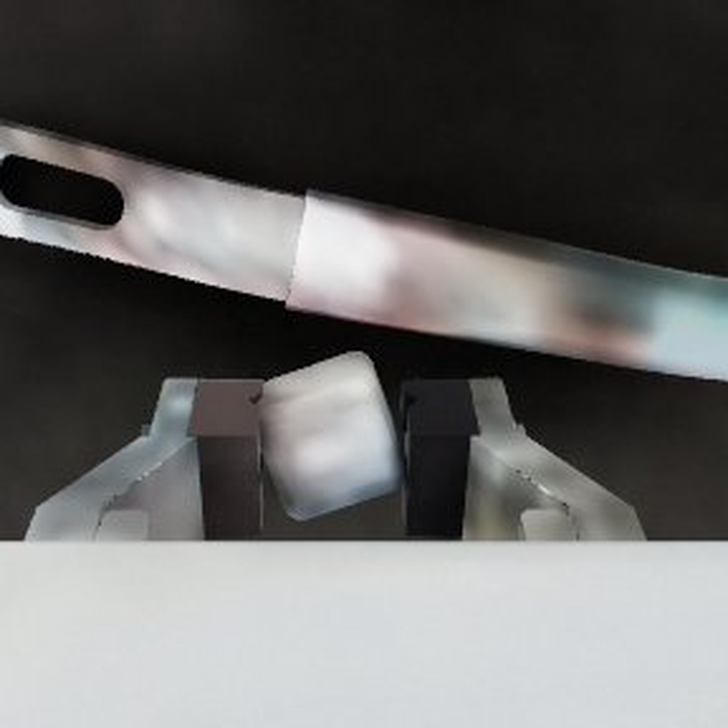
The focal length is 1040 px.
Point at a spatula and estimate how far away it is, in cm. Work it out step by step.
Pixel: (572, 319)
Opposite edges: (449, 338), (474, 225)
Size in the image = sqrt((474 - 449)^2 + (338 - 225)^2) = 116 px
Physical size ≈ 2.0 cm
Depth = focal length * physical size / size in the image = 1040 * 2.0 / 116 = 17.9 cm
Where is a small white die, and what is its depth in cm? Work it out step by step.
Pixel: (334, 415)
Opposite edges: (305, 369), (350, 505)
Size in the image = sqrt((350 - 305)^2 + (505 - 369)^2) = 143 px
Physical size ≈ 2.1 cm
Depth = focal length * physical size / size in the image = 1040 * 2.1 / 143 = 15.3 cm
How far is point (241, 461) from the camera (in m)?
0.141
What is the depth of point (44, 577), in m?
0.102
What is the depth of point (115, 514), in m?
0.122
